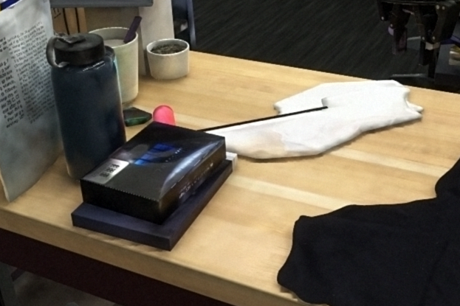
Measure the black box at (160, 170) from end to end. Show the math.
Real span ≈ 18.4 cm
Endpoints: (110, 210), (208, 132)
Span in the image = √((208 − 110)² + (210 − 132)²) = 125 px
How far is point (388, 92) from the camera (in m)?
1.20
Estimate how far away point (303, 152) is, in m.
1.03
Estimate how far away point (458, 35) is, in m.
1.44
